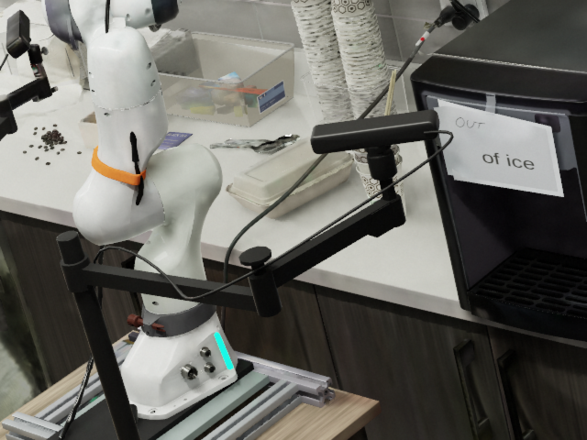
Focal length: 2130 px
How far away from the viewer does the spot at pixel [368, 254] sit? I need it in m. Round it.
approx. 3.9 m
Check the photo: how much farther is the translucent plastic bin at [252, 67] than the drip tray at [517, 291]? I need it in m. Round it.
approx. 1.1 m
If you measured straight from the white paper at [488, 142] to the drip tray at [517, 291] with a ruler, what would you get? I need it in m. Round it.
approx. 0.3 m
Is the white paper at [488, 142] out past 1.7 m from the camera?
yep
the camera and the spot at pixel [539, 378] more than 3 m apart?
yep
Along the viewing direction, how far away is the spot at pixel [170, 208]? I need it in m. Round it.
approx. 3.4 m
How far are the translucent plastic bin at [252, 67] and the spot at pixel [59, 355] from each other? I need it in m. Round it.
approx. 0.8 m
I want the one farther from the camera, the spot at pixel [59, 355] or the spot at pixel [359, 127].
the spot at pixel [59, 355]
